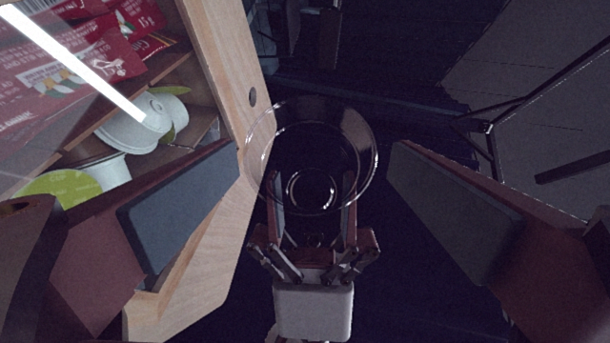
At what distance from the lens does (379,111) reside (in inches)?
61.52

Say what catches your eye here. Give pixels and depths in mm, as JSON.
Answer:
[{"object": "clear plastic cup", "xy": [298, 143], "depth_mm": 148}]

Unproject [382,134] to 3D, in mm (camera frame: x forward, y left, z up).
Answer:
(1762, -723, 342)

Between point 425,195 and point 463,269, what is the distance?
0.023 m

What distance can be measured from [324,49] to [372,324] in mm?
1869

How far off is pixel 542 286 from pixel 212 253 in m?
0.485

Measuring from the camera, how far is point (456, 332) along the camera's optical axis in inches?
46.32

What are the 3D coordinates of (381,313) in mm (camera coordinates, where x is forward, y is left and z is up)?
(1220, -495, -919)

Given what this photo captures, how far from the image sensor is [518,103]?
1.264m

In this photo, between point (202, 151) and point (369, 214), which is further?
point (369, 214)

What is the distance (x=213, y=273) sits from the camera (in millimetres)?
442

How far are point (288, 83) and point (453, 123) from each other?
141.4 cm

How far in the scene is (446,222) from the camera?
54 millimetres

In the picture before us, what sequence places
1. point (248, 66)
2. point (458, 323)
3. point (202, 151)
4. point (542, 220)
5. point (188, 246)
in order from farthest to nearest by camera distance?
1. point (458, 323)
2. point (248, 66)
3. point (188, 246)
4. point (202, 151)
5. point (542, 220)

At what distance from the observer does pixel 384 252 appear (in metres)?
1.364

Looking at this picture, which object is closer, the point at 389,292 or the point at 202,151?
the point at 202,151

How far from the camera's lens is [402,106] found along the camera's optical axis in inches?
65.77

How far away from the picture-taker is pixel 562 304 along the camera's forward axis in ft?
0.103
